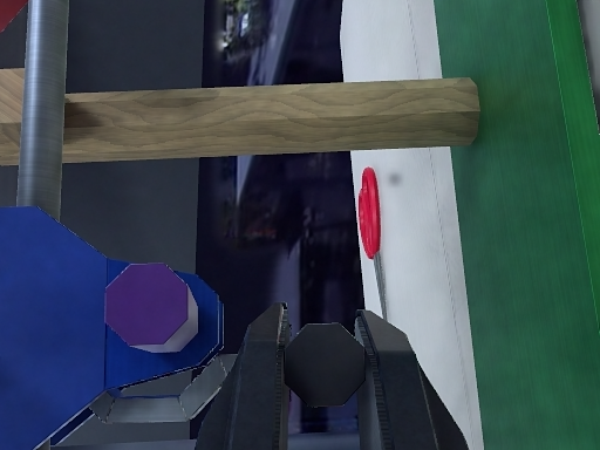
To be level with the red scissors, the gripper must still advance 14.2 inches.
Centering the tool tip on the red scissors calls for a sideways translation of 2.3 inches right.
